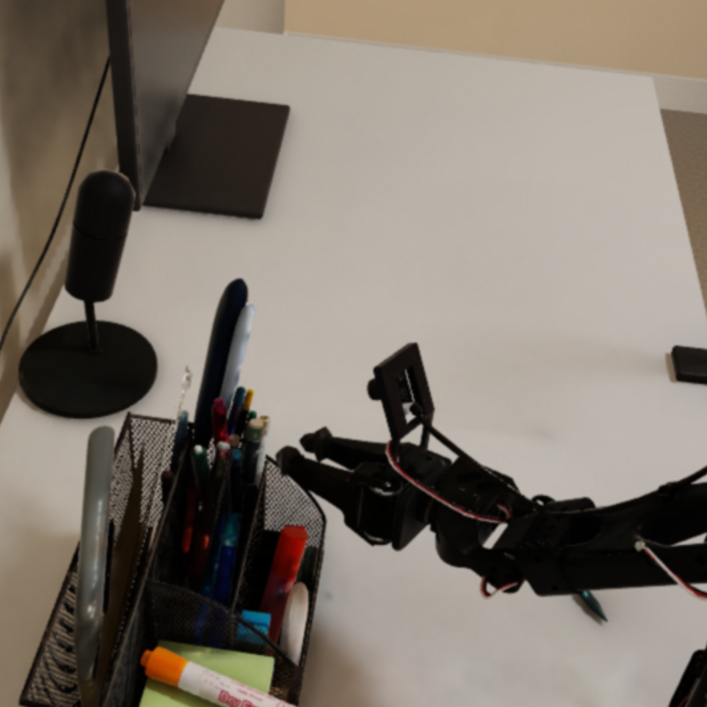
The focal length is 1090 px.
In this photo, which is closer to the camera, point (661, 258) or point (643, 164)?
point (661, 258)

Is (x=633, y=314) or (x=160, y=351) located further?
(x=633, y=314)

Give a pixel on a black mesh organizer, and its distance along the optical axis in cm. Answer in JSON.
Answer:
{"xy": [122, 702], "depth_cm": 62.2}

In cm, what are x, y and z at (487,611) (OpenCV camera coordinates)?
(9.7, 18.7, 78.1)

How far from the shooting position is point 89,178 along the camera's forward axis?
2.757 feet

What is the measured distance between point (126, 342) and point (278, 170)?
0.32 meters

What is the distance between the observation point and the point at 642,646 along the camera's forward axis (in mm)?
770

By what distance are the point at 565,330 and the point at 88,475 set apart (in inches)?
21.02

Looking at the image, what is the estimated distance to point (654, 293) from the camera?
1.07 metres

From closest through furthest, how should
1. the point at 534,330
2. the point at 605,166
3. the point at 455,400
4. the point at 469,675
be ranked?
the point at 469,675 < the point at 455,400 < the point at 534,330 < the point at 605,166

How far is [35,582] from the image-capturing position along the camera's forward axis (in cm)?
77.0

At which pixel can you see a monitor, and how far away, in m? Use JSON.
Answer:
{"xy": [170, 5], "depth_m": 0.942}

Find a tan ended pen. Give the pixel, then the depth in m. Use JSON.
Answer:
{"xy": [251, 436], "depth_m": 0.712}

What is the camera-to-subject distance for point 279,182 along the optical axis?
1.16m

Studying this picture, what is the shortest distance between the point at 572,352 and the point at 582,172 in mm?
311

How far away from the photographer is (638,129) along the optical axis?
1.30 meters

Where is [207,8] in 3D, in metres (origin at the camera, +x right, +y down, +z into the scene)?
(-0.149, -0.352, 1.118)

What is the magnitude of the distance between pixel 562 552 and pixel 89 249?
459mm

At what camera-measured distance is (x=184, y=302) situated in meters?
1.01

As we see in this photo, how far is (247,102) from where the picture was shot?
1.26 metres
